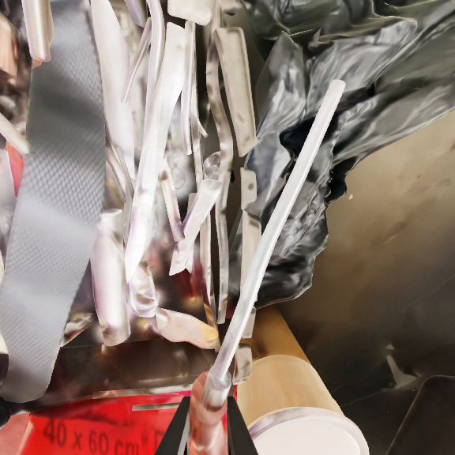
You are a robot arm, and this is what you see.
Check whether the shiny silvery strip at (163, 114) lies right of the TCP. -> No.
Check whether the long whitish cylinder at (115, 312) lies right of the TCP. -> No.
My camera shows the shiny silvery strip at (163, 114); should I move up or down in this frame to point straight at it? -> Up.
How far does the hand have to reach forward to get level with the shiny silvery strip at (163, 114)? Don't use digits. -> Sixty-three millimetres.
